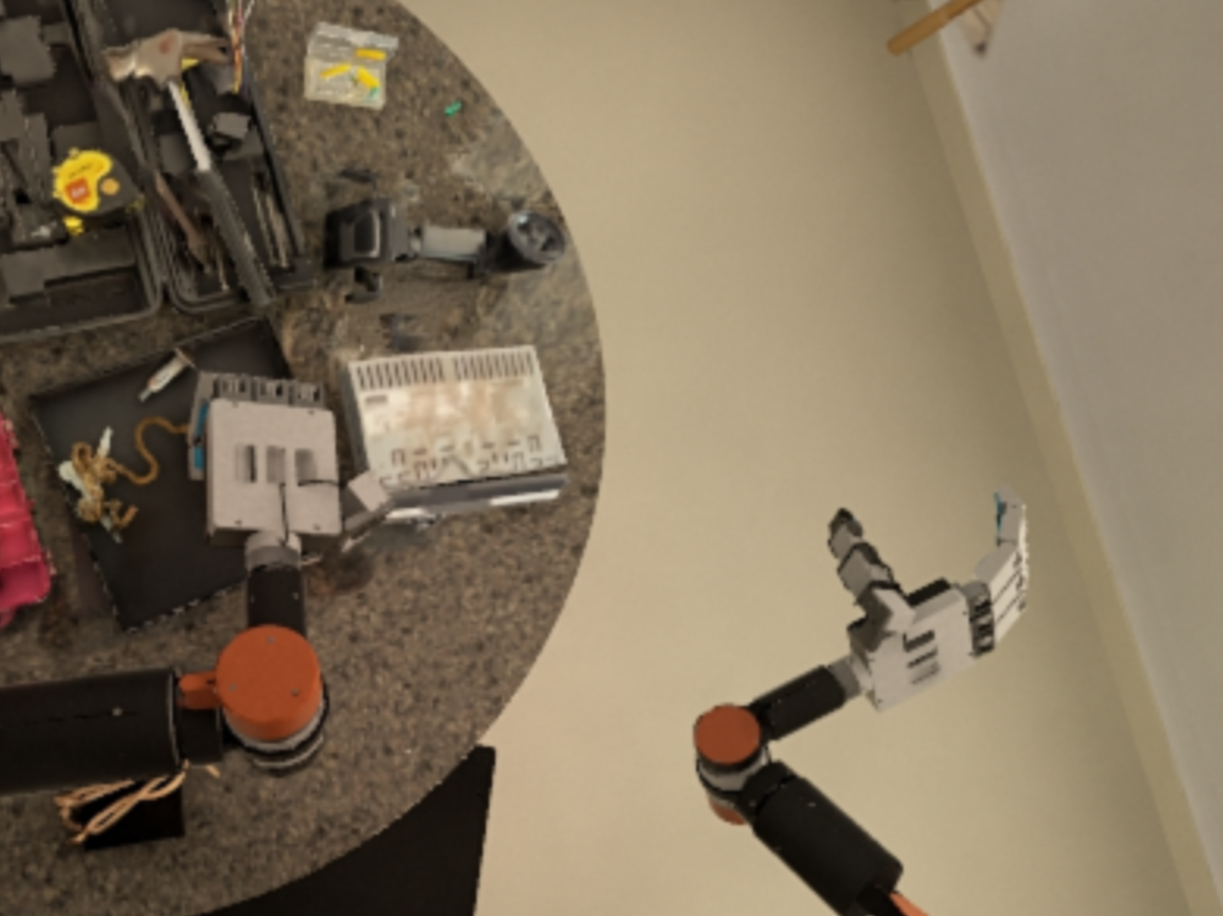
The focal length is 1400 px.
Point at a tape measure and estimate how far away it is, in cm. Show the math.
Position in the image: (95, 186)
Edge pixels: (41, 209), (125, 172)
Span in the image = √((125 − 41)² + (209 − 172)²) = 92 px
Real span ≈ 8.1 cm
Depth = focal length × real span / span in the image = 1400 × 8.1 / 92 = 123.3 cm
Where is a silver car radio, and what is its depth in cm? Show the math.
Position in the image: (431, 396)
Edge pixels: (351, 452), (551, 411)
Span in the image = √((551 − 351)² + (452 − 411)²) = 204 px
Real span ≈ 19.4 cm
Depth = focal length × real span / span in the image = 1400 × 19.4 / 204 = 133.1 cm
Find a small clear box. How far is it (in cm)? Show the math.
Position in the image: (355, 39)
Edge pixels: (304, 58), (385, 74)
Span in the image = √((385 − 304)² + (74 − 58)²) = 83 px
Real span ≈ 8.0 cm
Depth = focal length × real span / span in the image = 1400 × 8.0 / 83 = 134.9 cm
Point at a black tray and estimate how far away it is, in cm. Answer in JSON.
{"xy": [155, 563], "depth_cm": 123.7}
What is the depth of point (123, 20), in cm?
127.1
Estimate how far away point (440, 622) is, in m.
1.330
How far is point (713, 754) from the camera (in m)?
1.371
